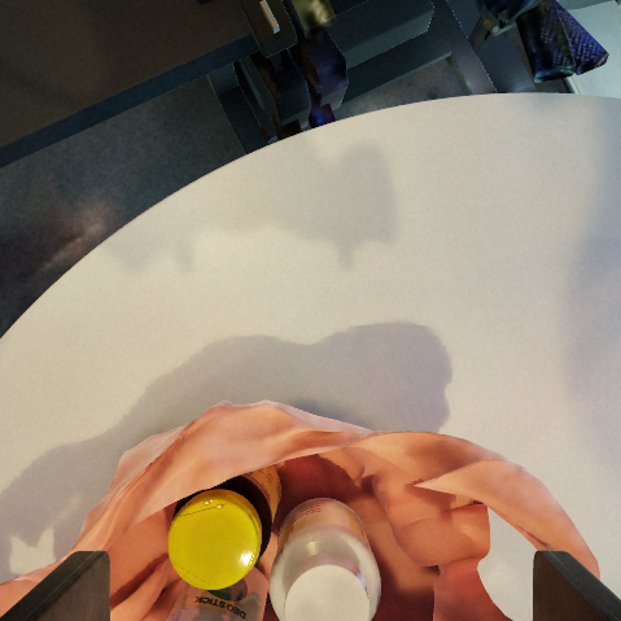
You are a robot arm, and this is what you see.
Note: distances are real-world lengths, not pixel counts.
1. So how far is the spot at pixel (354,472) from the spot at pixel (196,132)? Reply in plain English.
The distance from the spot at pixel (354,472) to the spot at pixel (196,132) is 129.9 cm.
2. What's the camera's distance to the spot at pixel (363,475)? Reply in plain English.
The range from the camera to the spot at pixel (363,475) is 34.0 cm.
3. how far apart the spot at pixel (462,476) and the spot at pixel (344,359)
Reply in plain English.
The 3D distance between the spot at pixel (462,476) and the spot at pixel (344,359) comes to 15.9 cm.
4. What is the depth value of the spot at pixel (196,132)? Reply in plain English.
The z-distance from the camera to the spot at pixel (196,132) is 147.6 cm.
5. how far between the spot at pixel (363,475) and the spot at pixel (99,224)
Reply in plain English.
The actual distance between the spot at pixel (363,475) and the spot at pixel (99,224) is close to 129.6 cm.
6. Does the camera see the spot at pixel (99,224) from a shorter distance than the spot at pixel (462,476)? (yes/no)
no
